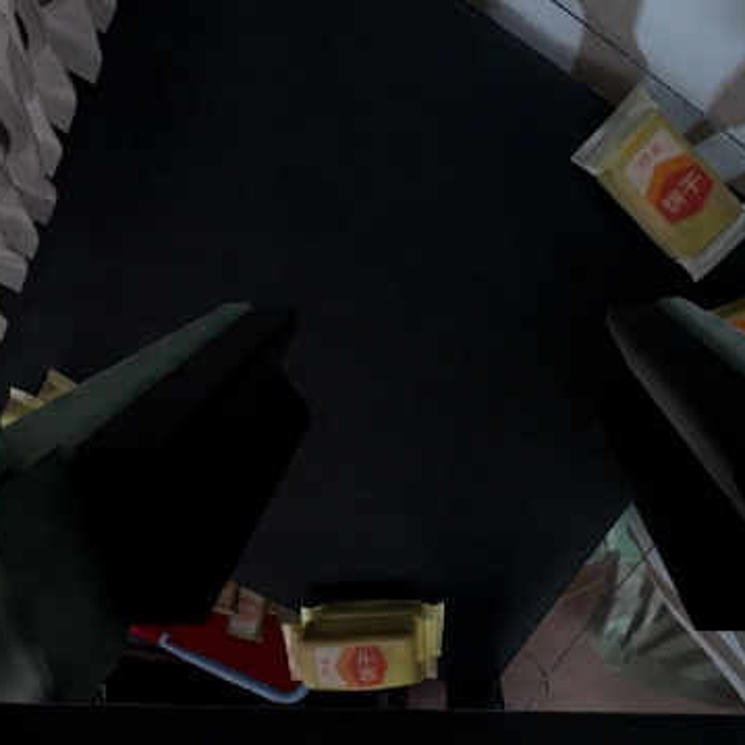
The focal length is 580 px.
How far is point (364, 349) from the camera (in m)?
0.33
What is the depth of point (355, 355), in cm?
33.1
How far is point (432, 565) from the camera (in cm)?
37.4
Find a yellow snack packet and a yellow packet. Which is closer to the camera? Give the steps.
Yellow snack packet: at (330, 609), depth ≈ 37.1 cm
Yellow packet: at (696, 227), depth ≈ 28.8 cm
Depths: 28.8 < 37.1
Answer: yellow packet
